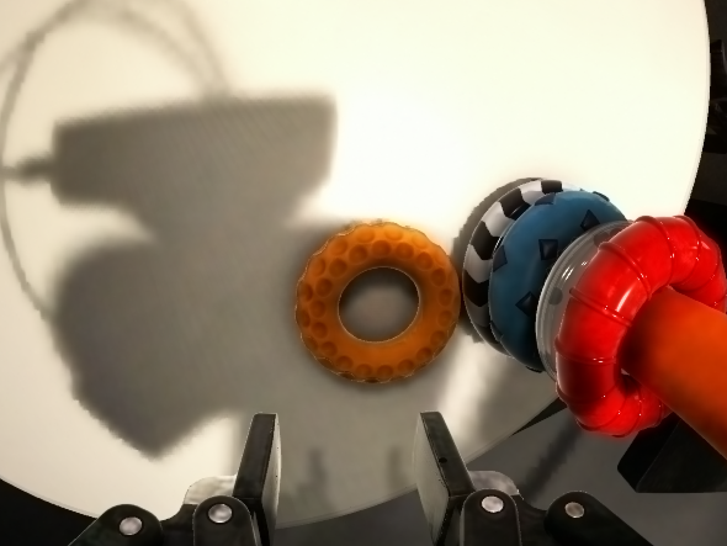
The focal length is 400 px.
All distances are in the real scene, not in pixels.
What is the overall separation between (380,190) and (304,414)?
14.0 centimetres

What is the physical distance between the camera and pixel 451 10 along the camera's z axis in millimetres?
186

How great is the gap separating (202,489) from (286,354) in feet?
0.47

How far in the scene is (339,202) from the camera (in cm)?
20.5

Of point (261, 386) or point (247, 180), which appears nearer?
point (247, 180)

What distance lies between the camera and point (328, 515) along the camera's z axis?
26.1 cm

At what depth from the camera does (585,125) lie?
8.33 inches

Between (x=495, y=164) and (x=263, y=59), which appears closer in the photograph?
(x=263, y=59)

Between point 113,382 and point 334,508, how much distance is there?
17.9 centimetres

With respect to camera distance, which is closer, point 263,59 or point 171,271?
point 263,59

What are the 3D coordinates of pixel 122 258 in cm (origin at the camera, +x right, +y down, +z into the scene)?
(-13.3, -0.9, 19.6)

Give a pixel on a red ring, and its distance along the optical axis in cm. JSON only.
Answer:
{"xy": [601, 303], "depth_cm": 11.9}

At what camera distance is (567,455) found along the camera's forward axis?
1350mm

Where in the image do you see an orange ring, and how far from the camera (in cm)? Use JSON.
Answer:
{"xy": [327, 342], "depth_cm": 19.9}

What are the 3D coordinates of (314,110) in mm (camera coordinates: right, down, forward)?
(-23, -82, 192)

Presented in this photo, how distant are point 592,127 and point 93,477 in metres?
0.42

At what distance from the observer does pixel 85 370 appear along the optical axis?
208mm

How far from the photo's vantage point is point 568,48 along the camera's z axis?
0.20m

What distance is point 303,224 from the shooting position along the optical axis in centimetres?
20.6
